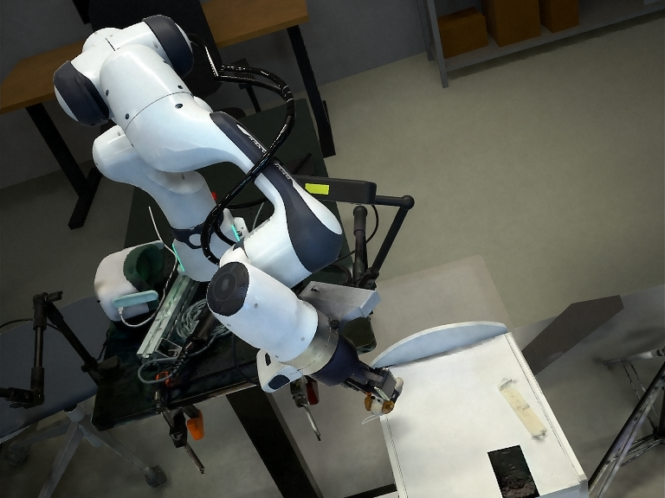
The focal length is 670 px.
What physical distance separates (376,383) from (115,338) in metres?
0.83

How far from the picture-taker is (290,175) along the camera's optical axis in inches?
36.31

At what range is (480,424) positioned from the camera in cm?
103.1

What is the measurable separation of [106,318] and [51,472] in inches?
20.20

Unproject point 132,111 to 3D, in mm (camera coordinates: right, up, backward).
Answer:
(-269, 186, -906)

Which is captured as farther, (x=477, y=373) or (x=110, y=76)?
(x=477, y=373)

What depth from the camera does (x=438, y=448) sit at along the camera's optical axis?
1.01 m

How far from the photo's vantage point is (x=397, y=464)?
1.01 meters

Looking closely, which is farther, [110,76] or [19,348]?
[19,348]

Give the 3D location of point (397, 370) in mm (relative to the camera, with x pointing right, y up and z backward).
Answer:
(111, -209, -1156)

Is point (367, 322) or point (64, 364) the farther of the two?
point (64, 364)

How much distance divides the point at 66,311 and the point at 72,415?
1.096 feet

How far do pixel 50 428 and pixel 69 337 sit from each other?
3.319 feet

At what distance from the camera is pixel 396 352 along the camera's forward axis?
1152 mm

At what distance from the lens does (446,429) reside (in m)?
1.04

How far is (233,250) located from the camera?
0.91m

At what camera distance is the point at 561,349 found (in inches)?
82.93
